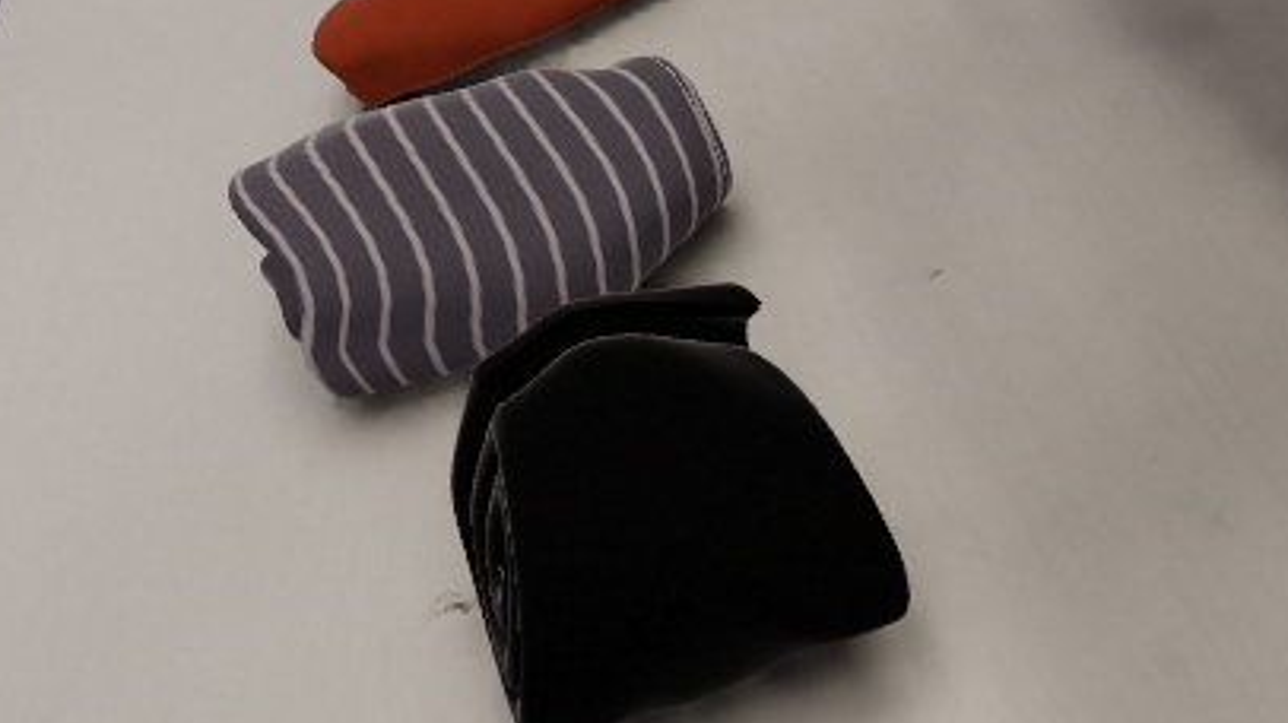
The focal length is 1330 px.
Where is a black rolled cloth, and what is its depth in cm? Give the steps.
Location: (578, 451)
Edge pixels: (594, 298), (724, 687)
Apparent size = √((724 − 594)² + (687 − 298)²) = 410 px
Actual size ≈ 6.6 cm
Distance from the camera = focal length × actual size ÷ apparent size = 1330 × 6.6 ÷ 410 = 21.4 cm
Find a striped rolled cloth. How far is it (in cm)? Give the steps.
Location: (391, 214)
Edge pixels: (279, 302), (704, 102)
Apparent size = √((704 − 279)² + (302 − 102)²) = 470 px
Actual size ≈ 10.2 cm
Distance from the camera = focal length × actual size ÷ apparent size = 1330 × 10.2 ÷ 470 = 28.9 cm
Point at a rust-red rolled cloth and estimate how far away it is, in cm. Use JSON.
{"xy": [382, 45], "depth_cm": 37.4}
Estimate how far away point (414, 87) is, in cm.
38.9
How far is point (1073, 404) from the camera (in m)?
0.249
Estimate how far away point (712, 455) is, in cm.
19.8
